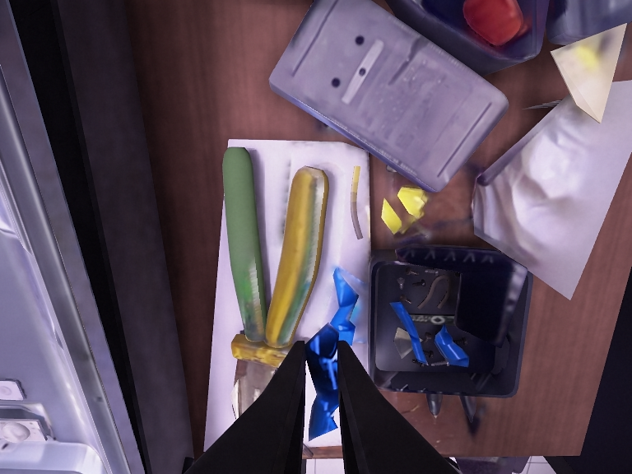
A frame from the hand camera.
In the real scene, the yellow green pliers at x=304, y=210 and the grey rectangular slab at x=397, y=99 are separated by 7.9 cm, point to point.
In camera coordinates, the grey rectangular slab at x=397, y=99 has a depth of 15.8 cm.
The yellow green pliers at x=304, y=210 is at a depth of 15.5 cm.
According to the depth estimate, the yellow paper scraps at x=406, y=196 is 18.9 cm from the camera.
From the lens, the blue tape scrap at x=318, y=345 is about 10.0 cm away.
